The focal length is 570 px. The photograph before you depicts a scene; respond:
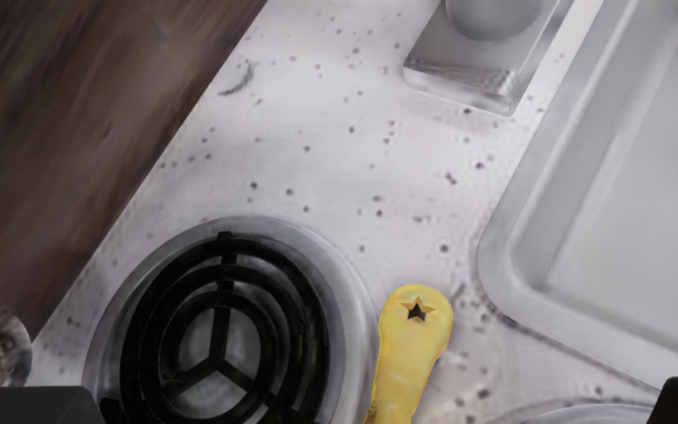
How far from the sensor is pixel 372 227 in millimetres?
251

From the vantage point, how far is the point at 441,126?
0.26 m

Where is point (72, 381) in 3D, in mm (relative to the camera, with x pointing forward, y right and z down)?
(267, -124, 79)

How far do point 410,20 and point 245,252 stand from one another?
0.15 m

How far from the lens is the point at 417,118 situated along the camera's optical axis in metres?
0.27

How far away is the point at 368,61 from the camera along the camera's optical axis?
0.952 feet

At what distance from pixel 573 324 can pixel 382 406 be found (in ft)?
0.24

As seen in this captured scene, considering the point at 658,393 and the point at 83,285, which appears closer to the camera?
the point at 658,393

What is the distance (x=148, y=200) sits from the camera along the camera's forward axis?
0.979ft

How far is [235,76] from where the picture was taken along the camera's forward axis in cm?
31.6

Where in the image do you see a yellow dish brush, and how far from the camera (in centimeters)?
[411, 350], 20.5 centimeters

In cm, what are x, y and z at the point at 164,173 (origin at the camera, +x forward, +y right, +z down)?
(30.2, -9.2, -2.0)

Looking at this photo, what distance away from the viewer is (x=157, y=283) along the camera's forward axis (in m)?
0.25

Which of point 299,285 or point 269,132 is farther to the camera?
point 269,132

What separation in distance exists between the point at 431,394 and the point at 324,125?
5.36 inches

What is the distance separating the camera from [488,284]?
222 millimetres

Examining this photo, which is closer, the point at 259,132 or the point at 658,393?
the point at 658,393

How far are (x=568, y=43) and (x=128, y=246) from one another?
0.761 ft
